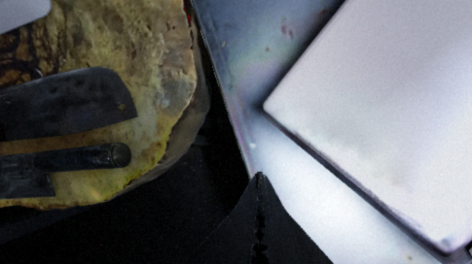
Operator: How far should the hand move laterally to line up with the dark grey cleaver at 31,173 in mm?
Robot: Left by 382 millimetres
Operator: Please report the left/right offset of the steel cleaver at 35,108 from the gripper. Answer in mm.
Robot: Left by 368 millimetres
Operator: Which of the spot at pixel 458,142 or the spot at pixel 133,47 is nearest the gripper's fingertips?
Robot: The spot at pixel 458,142
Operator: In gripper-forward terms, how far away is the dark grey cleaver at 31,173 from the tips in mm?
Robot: 157 millimetres
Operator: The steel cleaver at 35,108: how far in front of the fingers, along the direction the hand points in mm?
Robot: 214 millimetres
